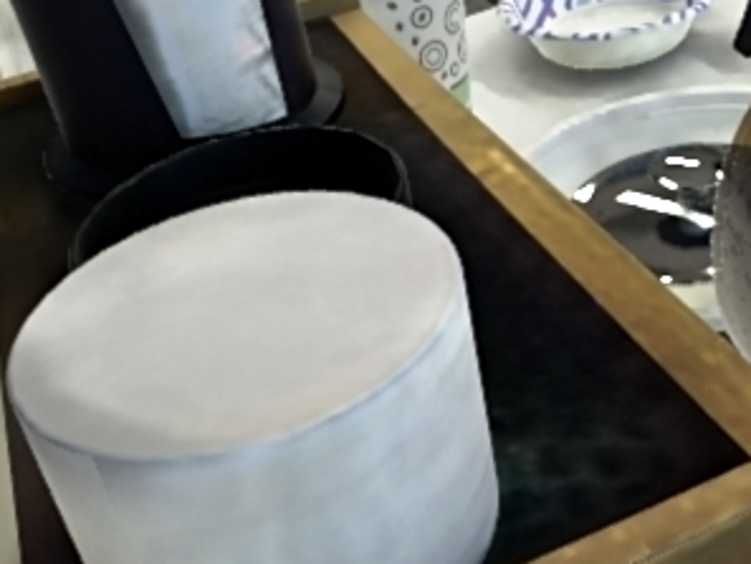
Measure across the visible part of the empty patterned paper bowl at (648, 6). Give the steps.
Physical span ≈ 14.0 cm
Opposite edges: (495, 10), (707, 10)
Span in pixels = 707 - 495 = 212 px
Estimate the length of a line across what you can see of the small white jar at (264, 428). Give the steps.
Physical span ≈ 5.7 cm
Opposite edges: (63, 518), (472, 336)
Span in pixels = sqrt((472 - 63)^2 + (518 - 336)^2) = 448 px
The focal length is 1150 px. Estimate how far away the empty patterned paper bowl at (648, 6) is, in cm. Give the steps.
Depth = focal length * physical span / span in pixels = 1150 * 14.0 / 212 = 75.9 cm
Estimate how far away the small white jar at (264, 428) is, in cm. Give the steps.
Depth = focal length * physical span / span in pixels = 1150 * 5.7 / 448 = 14.6 cm
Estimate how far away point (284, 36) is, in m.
0.287
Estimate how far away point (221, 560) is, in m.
0.141
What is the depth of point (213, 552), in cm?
14.1
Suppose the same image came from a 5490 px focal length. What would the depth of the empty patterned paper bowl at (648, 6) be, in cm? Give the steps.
Depth = focal length * physical span / span in pixels = 5490 * 14.0 / 212 = 362.5 cm
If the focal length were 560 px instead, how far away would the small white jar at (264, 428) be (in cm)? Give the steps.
Depth = focal length * physical span / span in pixels = 560 * 5.7 / 448 = 7.1 cm
